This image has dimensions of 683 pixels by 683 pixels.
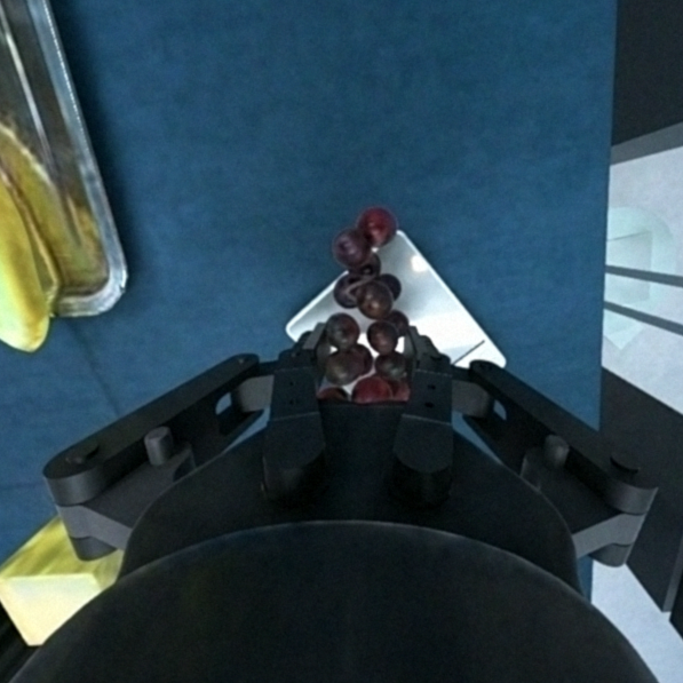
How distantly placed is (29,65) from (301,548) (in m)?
0.283

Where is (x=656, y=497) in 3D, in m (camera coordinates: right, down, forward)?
(0.344, 0.163, 0.275)

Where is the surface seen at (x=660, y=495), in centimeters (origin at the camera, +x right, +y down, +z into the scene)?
(34.3, 15.9, 26.9)

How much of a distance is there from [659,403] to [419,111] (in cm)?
54.6

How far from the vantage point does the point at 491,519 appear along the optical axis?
0.053m

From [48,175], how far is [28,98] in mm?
41

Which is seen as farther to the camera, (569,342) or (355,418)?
(569,342)

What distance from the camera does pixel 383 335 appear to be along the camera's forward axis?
0.430 ft

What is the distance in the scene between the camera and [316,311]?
0.185 metres

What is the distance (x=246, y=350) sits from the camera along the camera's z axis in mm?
224

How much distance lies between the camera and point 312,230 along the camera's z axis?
0.181 meters

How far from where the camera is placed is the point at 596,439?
0.066 metres

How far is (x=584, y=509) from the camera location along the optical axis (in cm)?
5.9

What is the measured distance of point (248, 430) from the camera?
0.255 m

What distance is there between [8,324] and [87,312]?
0.033 metres

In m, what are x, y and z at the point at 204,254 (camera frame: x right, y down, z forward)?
(-0.090, -0.065, 0.197)

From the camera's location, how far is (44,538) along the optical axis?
0.261m

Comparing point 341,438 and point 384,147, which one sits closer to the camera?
point 341,438

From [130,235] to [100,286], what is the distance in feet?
0.139

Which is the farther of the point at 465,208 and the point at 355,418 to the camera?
the point at 465,208

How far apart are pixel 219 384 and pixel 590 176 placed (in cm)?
23.8

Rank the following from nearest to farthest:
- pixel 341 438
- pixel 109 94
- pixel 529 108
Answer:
pixel 341 438
pixel 529 108
pixel 109 94

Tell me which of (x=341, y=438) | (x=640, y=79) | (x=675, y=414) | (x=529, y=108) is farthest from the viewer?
(x=675, y=414)
